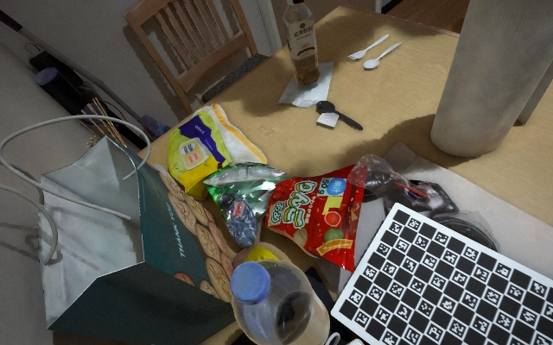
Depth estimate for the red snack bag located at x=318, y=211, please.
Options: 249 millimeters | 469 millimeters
469 millimeters
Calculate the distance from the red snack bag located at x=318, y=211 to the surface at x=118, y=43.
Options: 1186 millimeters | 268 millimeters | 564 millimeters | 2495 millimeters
1186 millimeters
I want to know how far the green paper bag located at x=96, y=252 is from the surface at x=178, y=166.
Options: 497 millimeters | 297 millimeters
297 millimeters
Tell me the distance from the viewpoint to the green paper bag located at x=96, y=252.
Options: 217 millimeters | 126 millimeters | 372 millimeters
372 millimeters
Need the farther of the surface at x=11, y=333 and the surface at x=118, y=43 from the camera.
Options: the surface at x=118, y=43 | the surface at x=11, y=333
the surface at x=118, y=43
